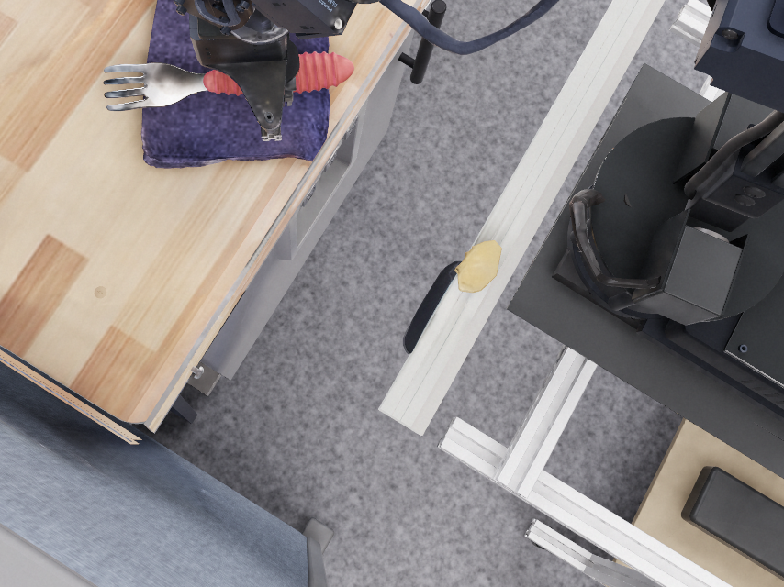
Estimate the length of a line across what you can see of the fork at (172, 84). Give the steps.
Physical size ~ 2.2 cm
Edge pixels: (171, 65), (173, 103)
Size in the image = sqrt((173 - 171)**2 + (103 - 65)**2) = 38 px
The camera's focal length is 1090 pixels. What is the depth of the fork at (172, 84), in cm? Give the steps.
Distance from the camera = focal length * physical size / size in the image = 1090 * 2.2 / 38 = 63.1 cm
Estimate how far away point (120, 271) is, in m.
0.63
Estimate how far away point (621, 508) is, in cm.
119.0
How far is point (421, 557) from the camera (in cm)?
116.2
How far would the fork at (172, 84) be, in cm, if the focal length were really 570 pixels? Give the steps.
Distance from the camera = focal length * physical size / size in the image = 570 * 2.2 / 38 = 33.0 cm
